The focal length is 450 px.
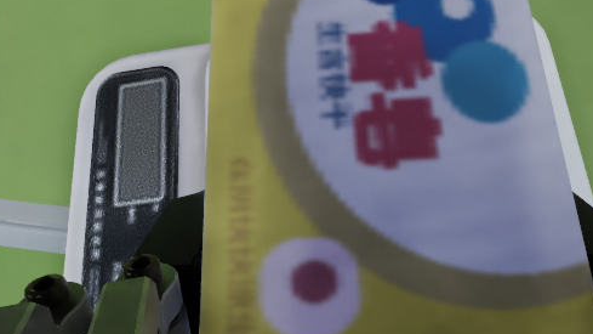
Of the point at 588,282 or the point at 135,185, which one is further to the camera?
the point at 135,185

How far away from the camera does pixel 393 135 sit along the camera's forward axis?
73 mm

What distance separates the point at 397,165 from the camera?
0.234 ft

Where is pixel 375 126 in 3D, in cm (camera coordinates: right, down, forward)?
(1.3, -0.7, 7.4)

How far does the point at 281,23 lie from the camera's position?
81mm

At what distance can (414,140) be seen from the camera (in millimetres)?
72

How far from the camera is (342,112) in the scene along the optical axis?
75 mm

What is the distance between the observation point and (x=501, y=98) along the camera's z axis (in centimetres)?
7.4

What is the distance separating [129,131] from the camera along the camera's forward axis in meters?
0.18

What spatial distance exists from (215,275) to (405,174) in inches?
1.32

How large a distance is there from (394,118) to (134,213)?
0.13 meters

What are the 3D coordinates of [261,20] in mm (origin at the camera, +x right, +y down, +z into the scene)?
(-6, -27, 82)

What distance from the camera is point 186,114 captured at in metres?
0.18

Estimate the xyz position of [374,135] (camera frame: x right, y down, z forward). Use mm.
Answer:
(13, -5, 73)

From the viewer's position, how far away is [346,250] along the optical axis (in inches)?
2.66

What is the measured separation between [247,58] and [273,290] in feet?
0.13

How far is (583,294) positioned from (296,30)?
0.202ft

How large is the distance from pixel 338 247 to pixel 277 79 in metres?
0.03

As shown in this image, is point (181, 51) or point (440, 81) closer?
point (440, 81)

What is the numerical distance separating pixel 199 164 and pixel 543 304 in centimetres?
13.6
